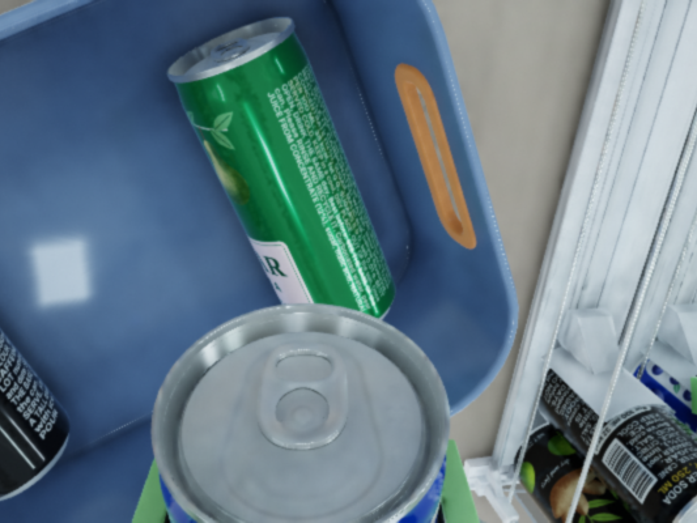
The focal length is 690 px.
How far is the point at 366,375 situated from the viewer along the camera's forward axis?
12.8 cm

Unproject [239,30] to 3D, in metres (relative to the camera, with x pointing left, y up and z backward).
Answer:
(0.044, 0.094, -0.280)

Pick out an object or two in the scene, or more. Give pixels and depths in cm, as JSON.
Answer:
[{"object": "green can", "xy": [255, 90], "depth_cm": 24.3}]

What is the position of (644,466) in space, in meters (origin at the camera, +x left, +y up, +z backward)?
(-0.144, -0.099, -0.336)

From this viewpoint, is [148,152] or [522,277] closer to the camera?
[148,152]

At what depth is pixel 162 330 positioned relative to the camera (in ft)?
1.075

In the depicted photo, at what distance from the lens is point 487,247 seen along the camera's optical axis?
27.0 centimetres

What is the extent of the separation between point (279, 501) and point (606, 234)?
32.0cm

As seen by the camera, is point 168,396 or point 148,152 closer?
point 168,396

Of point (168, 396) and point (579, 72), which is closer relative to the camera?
point (168, 396)

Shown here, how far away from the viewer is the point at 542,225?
380 mm

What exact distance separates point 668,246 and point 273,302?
0.767ft

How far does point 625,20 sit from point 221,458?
0.996 feet

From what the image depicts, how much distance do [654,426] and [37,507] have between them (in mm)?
304

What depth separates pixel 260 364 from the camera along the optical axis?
131 millimetres

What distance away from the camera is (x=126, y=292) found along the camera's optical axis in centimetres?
31.3

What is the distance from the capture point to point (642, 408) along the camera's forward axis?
1.182 feet

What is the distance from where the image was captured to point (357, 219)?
11.26 inches
